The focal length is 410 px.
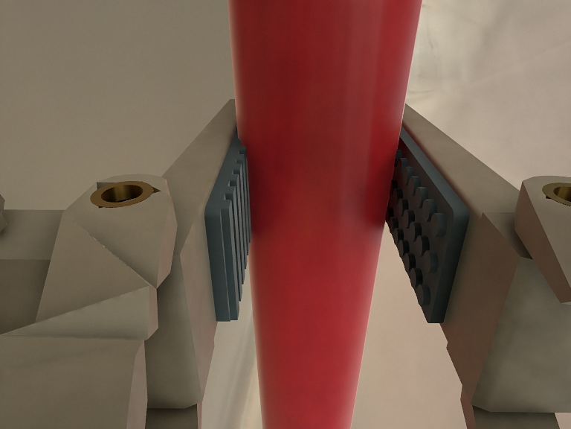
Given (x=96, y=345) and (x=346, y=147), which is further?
(x=346, y=147)

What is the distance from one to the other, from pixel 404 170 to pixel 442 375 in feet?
0.55

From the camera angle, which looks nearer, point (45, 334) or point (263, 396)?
point (45, 334)

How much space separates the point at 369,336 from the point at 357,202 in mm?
171

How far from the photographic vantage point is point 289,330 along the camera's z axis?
0.09m

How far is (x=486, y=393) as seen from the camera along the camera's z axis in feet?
0.16

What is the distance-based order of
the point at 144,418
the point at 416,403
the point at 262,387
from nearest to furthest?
the point at 144,418
the point at 262,387
the point at 416,403

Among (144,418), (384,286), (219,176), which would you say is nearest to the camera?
(144,418)

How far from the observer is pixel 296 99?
6.0 centimetres

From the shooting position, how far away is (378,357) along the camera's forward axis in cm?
21.5

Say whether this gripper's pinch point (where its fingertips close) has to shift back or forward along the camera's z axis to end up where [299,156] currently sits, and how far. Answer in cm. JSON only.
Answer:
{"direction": "back", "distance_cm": 3.6}

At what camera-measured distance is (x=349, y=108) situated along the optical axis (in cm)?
6.1

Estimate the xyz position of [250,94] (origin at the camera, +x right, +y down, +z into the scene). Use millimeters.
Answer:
(-5, -18, 62)

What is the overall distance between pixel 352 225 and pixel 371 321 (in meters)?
0.17

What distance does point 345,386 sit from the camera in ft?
0.35

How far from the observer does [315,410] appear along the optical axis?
110mm

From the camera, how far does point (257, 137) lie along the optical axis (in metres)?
0.07

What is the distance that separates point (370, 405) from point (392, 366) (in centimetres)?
2.3

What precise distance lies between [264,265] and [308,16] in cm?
4.7

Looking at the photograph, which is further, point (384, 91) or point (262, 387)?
point (262, 387)

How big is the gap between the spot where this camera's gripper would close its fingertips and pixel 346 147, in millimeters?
37

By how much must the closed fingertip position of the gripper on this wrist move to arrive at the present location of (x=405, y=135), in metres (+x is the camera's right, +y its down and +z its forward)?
(0.015, 0.003, -0.025)

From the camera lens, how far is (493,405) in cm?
4.8

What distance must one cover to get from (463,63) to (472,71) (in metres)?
0.02

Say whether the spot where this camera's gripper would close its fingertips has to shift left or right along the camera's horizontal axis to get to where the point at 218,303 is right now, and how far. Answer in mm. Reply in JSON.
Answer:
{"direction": "left", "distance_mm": 17}

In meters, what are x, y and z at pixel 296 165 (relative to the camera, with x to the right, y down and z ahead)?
(0.002, -0.008, 0.066)

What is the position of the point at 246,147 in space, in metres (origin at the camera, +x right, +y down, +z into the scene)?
(-0.007, -0.012, 0.071)
